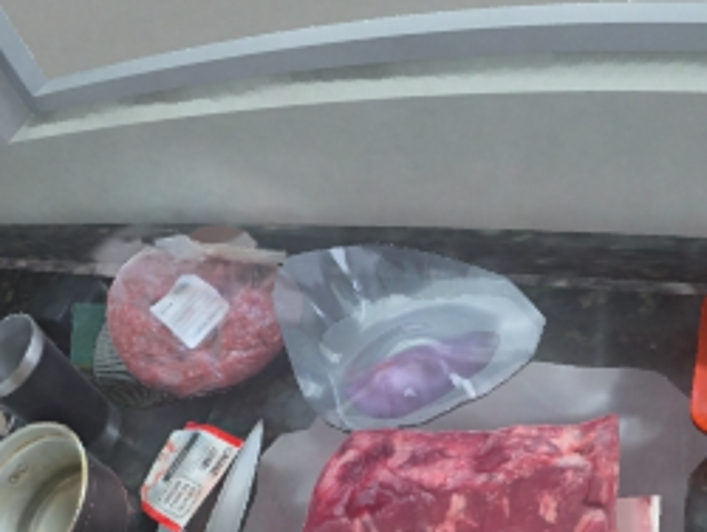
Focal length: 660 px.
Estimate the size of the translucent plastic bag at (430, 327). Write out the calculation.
True span ≈ 24.3 cm
Endpoints: (288, 351), (537, 310)
Apparent span = sqrt((537 - 288)^2 + (351 - 310)^2) = 252 px
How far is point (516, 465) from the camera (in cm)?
45.8
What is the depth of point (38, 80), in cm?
80.5
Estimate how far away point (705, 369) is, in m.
0.51
